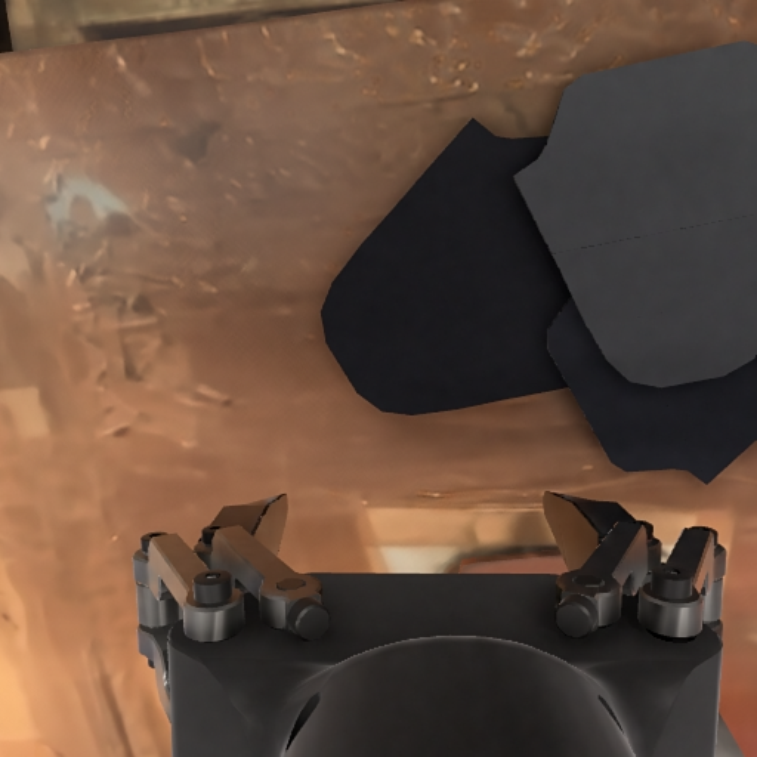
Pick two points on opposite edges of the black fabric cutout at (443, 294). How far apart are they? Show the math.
Physical size ≈ 9.5 cm
Edges: (426, 168), (460, 409)
Size in pixels = sqrt((460 - 426)^2 + (409 - 168)^2) = 243 px
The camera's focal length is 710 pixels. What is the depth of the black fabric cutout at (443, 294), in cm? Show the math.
Distance = focal length * physical size / size in pixels = 710 * 9.5 / 243 = 27.8 cm
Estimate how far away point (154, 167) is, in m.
0.269
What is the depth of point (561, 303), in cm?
27.5
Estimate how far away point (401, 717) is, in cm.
7.7
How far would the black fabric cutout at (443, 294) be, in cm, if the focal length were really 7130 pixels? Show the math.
Distance = focal length * physical size / size in pixels = 7130 * 9.5 / 243 = 278.7 cm
